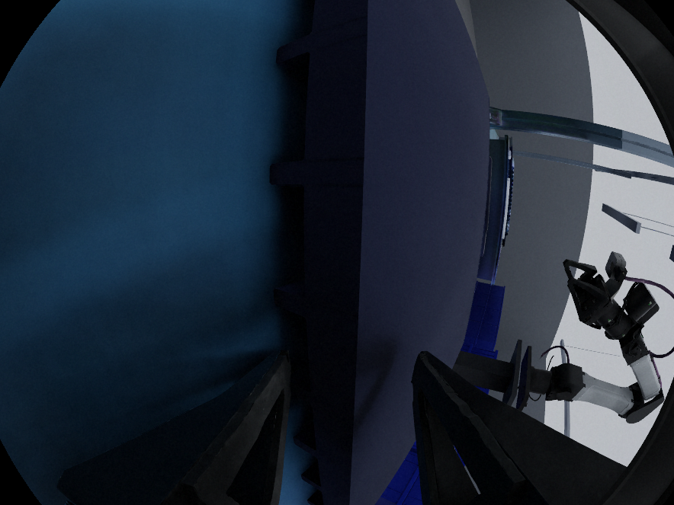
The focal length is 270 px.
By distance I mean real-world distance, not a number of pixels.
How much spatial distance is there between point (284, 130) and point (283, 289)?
0.050 metres

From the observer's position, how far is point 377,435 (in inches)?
4.02

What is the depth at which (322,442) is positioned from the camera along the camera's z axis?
0.091m

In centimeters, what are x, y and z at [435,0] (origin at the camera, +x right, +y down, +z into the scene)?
(4.7, -12.9, 8.9)

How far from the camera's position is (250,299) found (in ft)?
0.259

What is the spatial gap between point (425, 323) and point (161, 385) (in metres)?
0.119

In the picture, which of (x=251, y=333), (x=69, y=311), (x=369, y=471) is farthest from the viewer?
(x=369, y=471)

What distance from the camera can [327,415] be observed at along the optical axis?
84 mm

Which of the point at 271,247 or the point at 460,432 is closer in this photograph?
the point at 460,432

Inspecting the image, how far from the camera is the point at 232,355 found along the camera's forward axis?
7.5cm

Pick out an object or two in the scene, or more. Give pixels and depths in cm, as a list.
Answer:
- dark purple slab (414, 145): 8.2 cm
- blue-grey post (521, 117): 46.5 cm

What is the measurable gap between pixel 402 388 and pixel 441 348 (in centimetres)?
9.4

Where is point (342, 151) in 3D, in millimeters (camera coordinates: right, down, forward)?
(1, -24, 61)

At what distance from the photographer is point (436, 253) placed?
0.124 m

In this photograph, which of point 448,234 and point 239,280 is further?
point 448,234

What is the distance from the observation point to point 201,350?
66 mm

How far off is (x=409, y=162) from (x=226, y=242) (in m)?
0.060

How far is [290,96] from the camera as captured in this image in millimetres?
77
